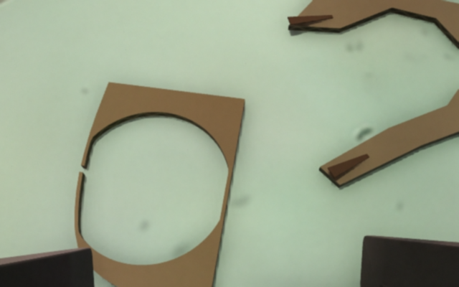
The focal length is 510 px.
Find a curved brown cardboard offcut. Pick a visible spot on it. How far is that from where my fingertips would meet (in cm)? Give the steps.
Where the fingertips would meet: at (227, 268), depth ~ 12.3 cm
Curved brown cardboard offcut: at (399, 135), depth ~ 17.1 cm
Ahead = object depth - fingertip depth = 17.1 - 12.3 = 4.8 cm
Right of the fingertips ~ 5.7 cm
Down from the fingertips ~ -3.3 cm
Distance = sqrt(ahead**2 + right**2 + down**2) = sqrt(4.8**2 + 5.7**2 + (-3.3)**2) = 8.1 cm
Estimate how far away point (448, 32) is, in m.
0.189
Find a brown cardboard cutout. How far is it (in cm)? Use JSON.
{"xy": [124, 106], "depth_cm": 17.9}
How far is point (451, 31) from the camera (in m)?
0.188
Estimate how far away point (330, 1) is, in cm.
19.6
